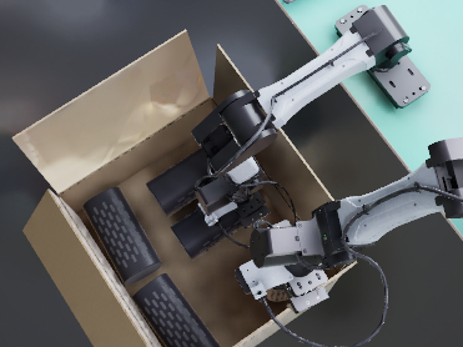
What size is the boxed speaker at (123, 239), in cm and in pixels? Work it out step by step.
True size ≈ 21.5 cm
Opposite edges: (98, 193), (144, 276)
Size in the image = √((144 - 98)² + (276 - 193)²) = 95 px
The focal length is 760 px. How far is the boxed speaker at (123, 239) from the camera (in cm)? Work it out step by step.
Distance from the camera = focal length · true size / size in the image = 760 · 21.5 / 95 = 172.0 cm
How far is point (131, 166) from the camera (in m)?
1.783
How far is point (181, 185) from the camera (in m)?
1.726
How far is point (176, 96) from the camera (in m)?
1.645
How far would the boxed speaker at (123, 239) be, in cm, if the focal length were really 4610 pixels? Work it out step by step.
Distance from the camera = focal length · true size / size in the image = 4610 · 21.5 / 95 = 1043.3 cm
